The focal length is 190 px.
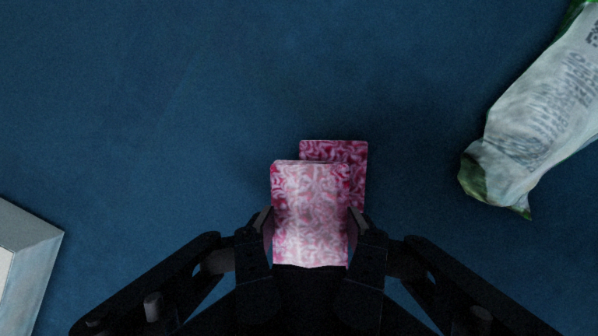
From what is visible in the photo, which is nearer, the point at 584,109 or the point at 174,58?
the point at 584,109

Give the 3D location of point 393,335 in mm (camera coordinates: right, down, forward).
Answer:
(26, 46, 53)

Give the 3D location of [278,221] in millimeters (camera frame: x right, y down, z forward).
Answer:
(-16, 41, 151)

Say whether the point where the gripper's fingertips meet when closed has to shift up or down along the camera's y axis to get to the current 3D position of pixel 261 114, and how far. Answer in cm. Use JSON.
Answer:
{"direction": "up", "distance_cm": 8.7}

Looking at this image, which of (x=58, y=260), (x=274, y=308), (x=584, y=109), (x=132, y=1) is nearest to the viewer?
(x=274, y=308)

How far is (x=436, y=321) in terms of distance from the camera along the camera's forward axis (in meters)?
0.078

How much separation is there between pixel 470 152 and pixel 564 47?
0.270ft

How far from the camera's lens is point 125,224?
207 millimetres

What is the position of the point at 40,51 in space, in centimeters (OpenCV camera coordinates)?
(-23.7, -10.6, 17.8)

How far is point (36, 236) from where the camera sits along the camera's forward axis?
19.6 cm

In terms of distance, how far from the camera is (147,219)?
0.204m

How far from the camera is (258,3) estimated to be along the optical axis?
157mm

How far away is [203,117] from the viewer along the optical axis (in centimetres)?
17.9

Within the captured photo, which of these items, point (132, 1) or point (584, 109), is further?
point (132, 1)

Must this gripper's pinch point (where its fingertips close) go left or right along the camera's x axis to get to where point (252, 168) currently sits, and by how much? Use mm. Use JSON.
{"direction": "left", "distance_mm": 53}

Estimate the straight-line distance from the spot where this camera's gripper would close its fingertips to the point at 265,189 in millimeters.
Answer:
60

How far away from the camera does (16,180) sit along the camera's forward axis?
0.206 m

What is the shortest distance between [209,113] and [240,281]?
0.513ft

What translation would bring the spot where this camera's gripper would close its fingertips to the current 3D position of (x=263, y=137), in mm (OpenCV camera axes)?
(-41, -68, 30)

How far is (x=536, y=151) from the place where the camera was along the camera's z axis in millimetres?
122

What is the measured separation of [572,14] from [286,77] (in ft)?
0.685

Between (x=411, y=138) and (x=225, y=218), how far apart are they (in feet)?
0.627

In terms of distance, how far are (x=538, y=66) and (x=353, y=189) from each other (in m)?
0.152

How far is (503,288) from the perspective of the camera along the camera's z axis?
19.1 centimetres

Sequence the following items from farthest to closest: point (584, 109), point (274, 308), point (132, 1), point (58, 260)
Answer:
point (58, 260) > point (132, 1) > point (584, 109) > point (274, 308)

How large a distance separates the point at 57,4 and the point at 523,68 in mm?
392

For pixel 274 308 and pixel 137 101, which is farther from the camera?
pixel 137 101
